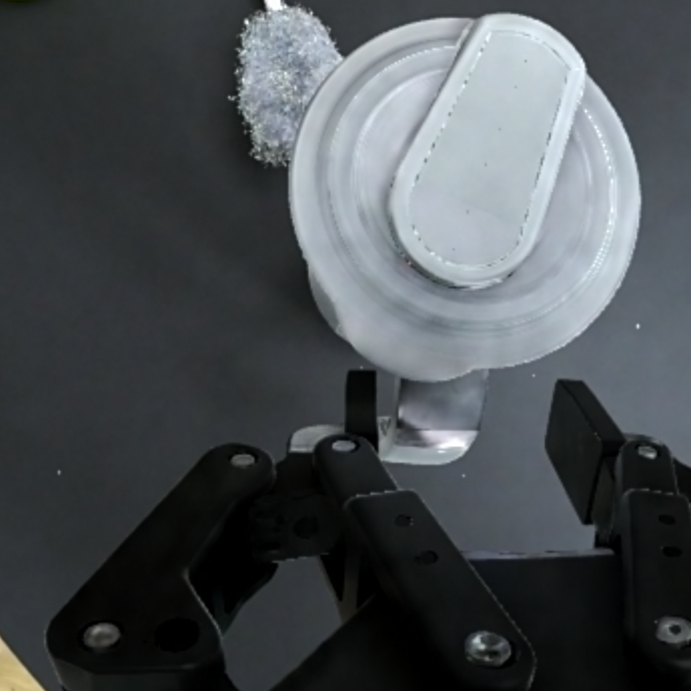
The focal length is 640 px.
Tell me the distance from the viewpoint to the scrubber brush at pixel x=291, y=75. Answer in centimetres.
32.5 centimetres

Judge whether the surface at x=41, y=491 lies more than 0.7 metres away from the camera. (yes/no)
No

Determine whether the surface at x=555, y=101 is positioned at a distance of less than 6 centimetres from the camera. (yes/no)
No

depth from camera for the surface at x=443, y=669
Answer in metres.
0.068 metres

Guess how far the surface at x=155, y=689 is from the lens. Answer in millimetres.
70 millimetres

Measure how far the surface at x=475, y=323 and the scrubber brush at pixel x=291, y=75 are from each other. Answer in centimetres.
23.9 centimetres

